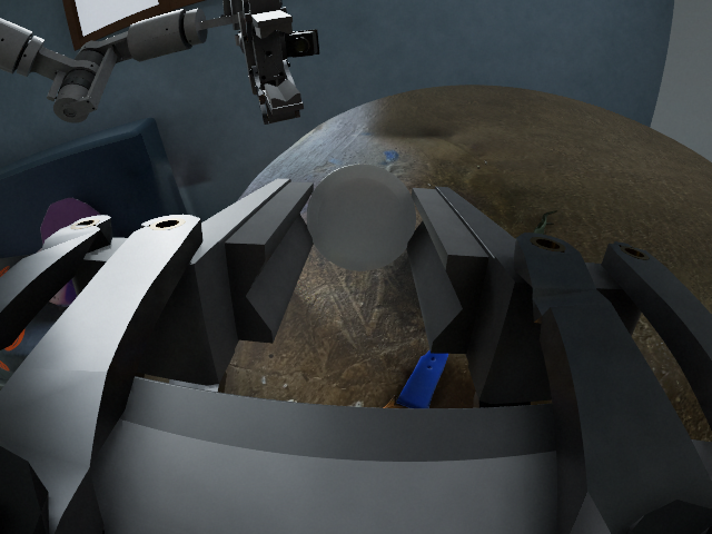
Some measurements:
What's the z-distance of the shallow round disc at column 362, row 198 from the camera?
about 108 millimeters
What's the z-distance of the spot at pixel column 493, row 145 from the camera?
about 478 millimeters
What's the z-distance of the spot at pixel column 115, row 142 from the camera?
about 990 millimeters
